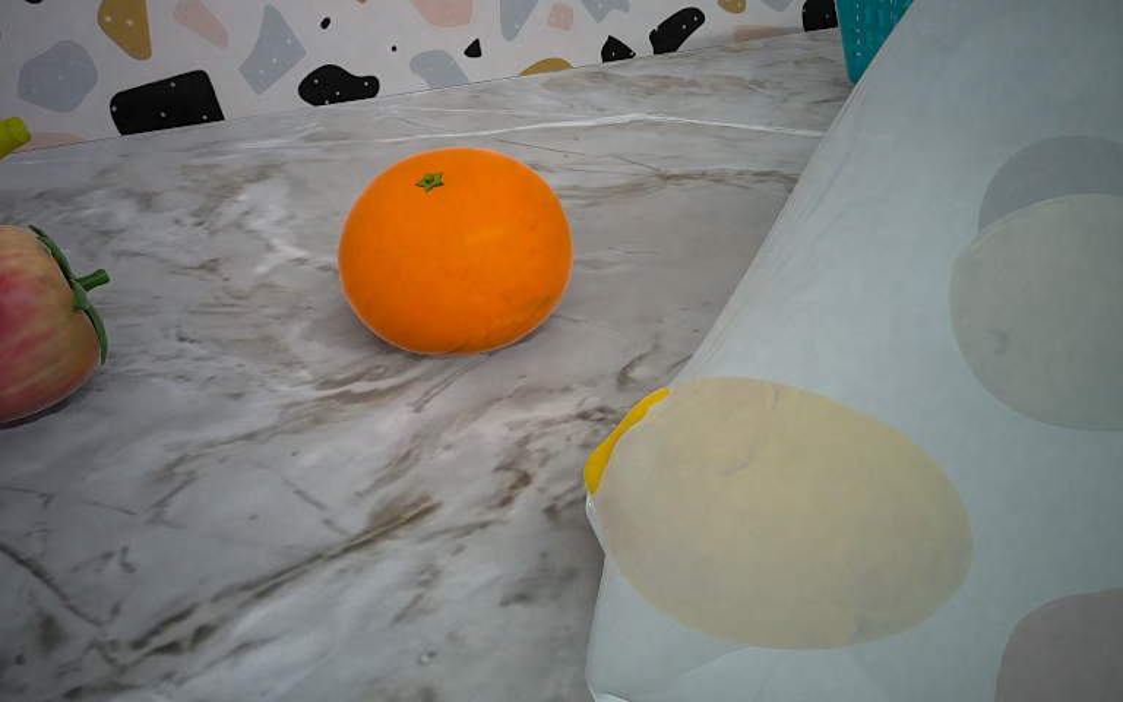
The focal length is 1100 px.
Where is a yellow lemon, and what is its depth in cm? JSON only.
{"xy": [592, 481], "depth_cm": 22.9}
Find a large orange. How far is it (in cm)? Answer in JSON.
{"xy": [468, 221], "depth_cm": 32.6}
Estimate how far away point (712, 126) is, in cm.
57.3
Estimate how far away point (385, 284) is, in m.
0.329
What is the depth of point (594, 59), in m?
0.745
